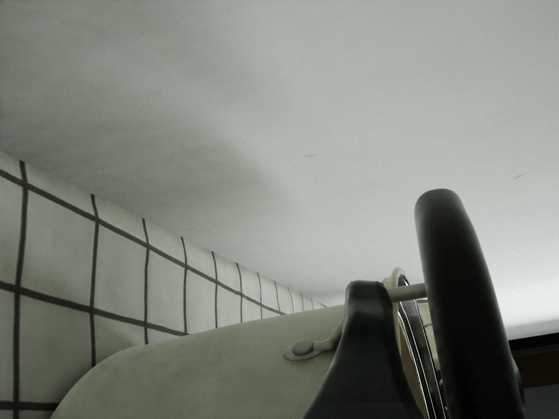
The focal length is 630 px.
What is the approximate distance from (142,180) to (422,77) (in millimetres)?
127

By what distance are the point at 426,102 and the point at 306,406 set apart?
0.124m

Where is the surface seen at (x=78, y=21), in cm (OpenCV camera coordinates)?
(-5.1, -4.8, 16.1)

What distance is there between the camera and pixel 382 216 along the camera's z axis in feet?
1.280

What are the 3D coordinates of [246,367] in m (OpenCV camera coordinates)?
(-0.011, 0.051, 0.200)

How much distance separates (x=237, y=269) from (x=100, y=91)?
0.271m

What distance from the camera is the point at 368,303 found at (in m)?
0.104

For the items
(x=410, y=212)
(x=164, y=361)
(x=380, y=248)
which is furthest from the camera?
(x=380, y=248)

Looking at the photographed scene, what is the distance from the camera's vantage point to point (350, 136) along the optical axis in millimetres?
259

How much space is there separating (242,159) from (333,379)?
0.631 ft

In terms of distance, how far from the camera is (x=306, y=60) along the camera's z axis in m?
0.196

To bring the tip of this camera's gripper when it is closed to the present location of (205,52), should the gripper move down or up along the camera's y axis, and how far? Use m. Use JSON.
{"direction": "up", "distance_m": 0.068}

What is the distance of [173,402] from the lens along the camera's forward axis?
0.196 m

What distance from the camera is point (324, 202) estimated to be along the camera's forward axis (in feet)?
1.127

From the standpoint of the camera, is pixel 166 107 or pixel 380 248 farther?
pixel 380 248

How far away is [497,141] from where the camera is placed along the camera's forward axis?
0.952 feet

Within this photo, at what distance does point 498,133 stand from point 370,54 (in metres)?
0.109

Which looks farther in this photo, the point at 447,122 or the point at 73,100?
the point at 447,122

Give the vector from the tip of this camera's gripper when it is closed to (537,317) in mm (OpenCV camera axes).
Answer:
(606, 249, 1458)

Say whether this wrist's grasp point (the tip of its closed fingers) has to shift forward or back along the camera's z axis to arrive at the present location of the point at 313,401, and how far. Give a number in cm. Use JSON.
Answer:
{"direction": "back", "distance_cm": 4.4}

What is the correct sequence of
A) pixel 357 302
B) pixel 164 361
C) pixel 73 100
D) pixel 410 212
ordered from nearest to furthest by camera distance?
pixel 357 302
pixel 73 100
pixel 164 361
pixel 410 212

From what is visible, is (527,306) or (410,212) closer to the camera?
(410,212)

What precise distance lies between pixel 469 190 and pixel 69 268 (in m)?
0.226

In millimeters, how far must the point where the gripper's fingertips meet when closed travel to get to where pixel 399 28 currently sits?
101

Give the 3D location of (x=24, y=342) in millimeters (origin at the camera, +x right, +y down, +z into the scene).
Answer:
(-88, 46, 218)

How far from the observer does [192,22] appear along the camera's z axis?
168mm

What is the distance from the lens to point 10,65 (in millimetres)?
175
